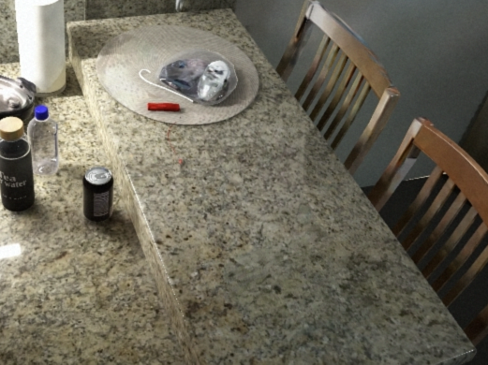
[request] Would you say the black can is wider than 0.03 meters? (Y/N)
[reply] Y
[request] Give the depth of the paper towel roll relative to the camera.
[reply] 1.60 meters
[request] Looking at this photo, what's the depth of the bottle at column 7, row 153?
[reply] 1.36 meters
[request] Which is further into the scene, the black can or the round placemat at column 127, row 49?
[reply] The round placemat
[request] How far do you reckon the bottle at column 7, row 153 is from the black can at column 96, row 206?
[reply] 0.22 meters
